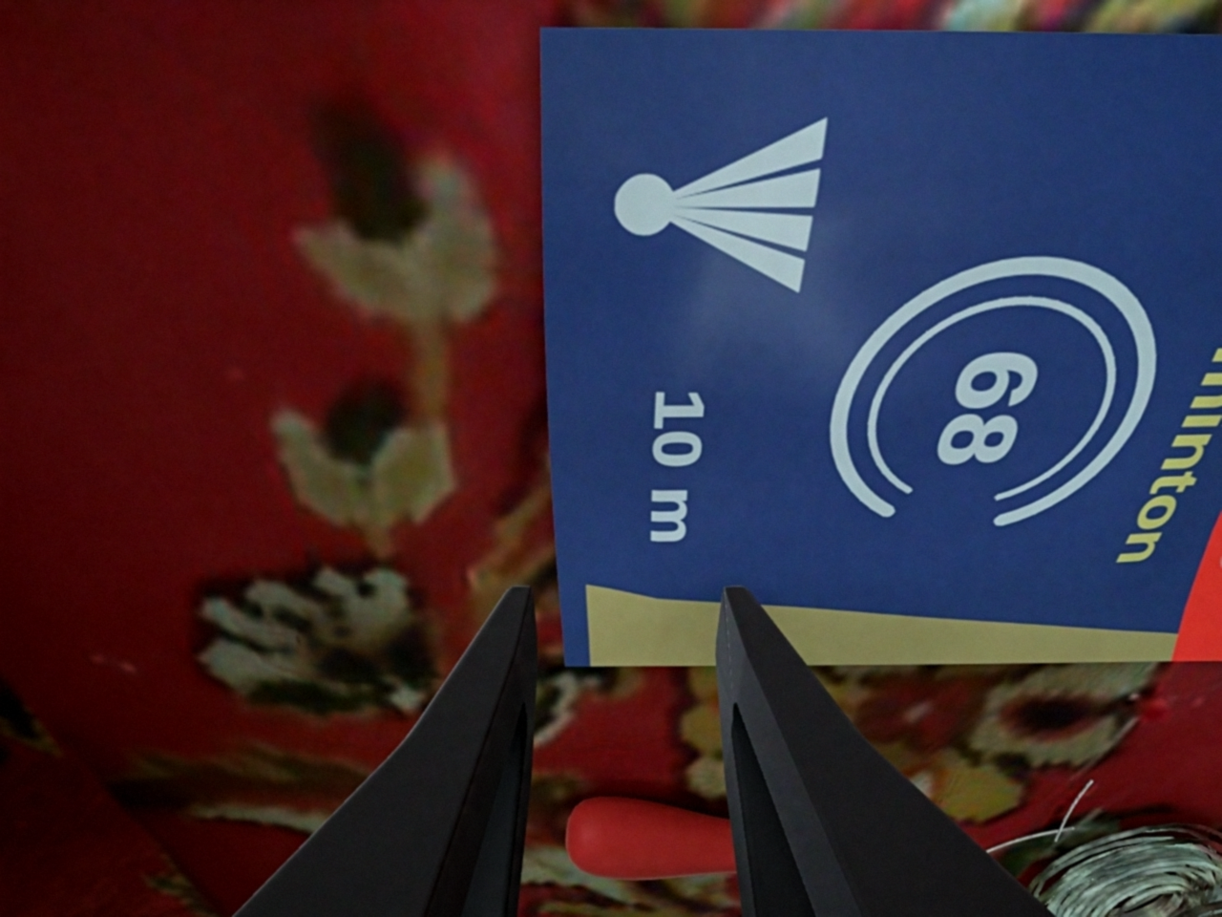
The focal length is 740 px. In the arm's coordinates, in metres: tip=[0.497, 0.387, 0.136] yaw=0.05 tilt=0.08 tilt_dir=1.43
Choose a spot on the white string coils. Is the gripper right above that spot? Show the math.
White string coils: pixel (1085, 884)
Where the gripper would land: (619, 453)
Error right in the picture ≈ 0.142 m
Error up in the picture ≈ -0.151 m
Picture right, in the arm's axes = (cos(yaw), sin(yaw)) = (cos(0.05), sin(0.05)) = (0.999, 0.050)
Picture up, in the arm's axes = (-sin(yaw), cos(yaw)) = (-0.050, 0.999)
Move = error right * picture right + error up * picture up = 0.142 * (0.999, 0.050) + (-0.151) * (-0.050, 0.999) = (0.149, -0.144) m
Goal = tip + move = (0.497, 0.387) + (0.149, -0.144) = (0.646, 0.243) m
Length of the move = sqrt(0.149^2 + (-0.144)^2) = 0.207 m
Lined up (within 0.02 m)? 0.207 >= 0.02, so no
